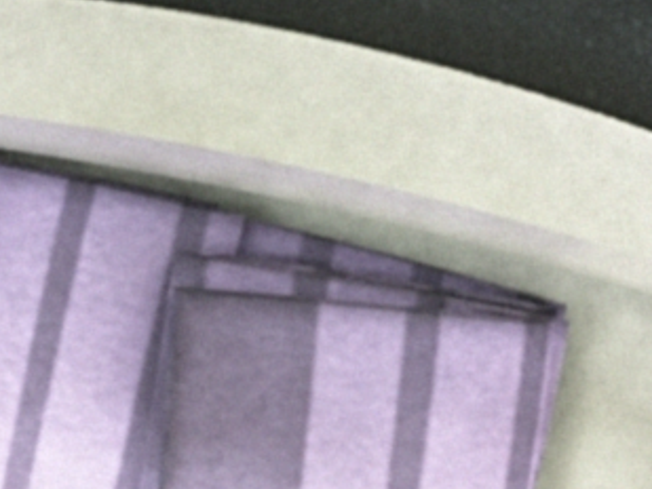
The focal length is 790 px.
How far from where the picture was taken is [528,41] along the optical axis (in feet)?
0.634

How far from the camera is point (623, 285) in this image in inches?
7.41

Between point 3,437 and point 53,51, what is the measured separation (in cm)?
9.0

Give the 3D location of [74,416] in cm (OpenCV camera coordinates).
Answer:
(-5.5, 3.7, 16.5)

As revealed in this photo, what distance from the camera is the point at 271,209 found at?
180 mm

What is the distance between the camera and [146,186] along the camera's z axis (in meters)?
0.178

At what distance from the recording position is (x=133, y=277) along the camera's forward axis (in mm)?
168

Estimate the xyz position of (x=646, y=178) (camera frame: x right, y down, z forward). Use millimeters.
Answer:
(56, -13, 133)

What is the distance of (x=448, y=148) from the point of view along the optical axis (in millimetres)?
129

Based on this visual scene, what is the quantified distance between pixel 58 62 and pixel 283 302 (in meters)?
0.067

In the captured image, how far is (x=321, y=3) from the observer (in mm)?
188

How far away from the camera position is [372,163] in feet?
0.420

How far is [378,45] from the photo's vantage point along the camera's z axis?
18.9cm

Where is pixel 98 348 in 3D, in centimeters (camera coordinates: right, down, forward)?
(-5.0, 2.2, 16.7)

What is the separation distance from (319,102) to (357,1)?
0.072 m
